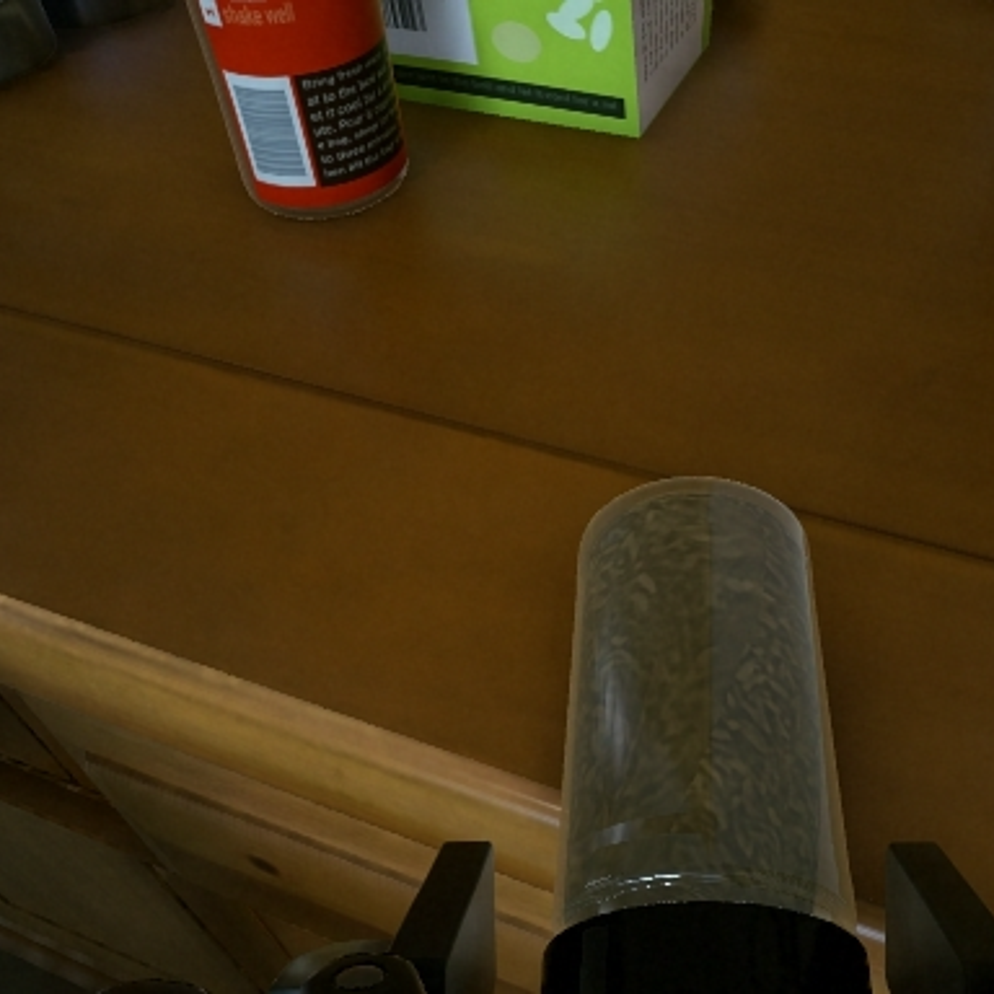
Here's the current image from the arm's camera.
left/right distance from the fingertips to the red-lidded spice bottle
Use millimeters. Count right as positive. -103
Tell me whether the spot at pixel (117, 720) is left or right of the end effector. left
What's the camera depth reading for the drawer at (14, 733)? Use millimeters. 448
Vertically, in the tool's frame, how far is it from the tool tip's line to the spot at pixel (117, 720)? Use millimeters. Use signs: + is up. 7
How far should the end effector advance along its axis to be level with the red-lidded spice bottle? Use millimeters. 151
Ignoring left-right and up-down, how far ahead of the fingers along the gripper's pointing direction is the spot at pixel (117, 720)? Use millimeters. 75
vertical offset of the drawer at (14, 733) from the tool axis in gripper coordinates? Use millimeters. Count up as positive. -56
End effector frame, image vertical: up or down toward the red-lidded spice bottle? up
